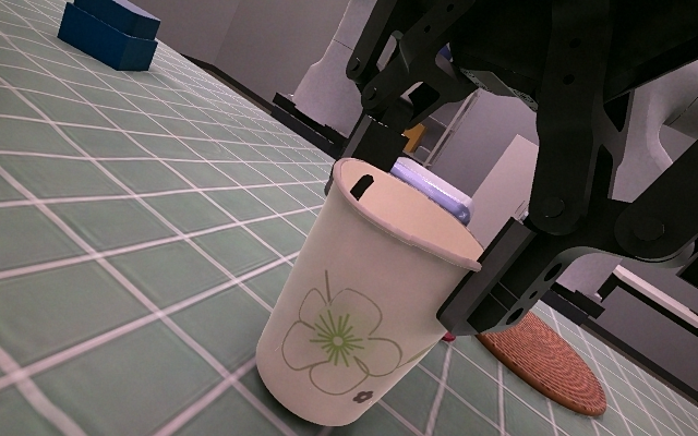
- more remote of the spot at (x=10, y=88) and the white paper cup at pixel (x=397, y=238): The spot at (x=10, y=88)
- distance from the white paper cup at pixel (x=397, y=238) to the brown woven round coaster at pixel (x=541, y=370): 0.244 m
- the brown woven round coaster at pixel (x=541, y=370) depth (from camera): 0.283 m
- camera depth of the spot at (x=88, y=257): 0.156 m
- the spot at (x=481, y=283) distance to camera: 0.103 m
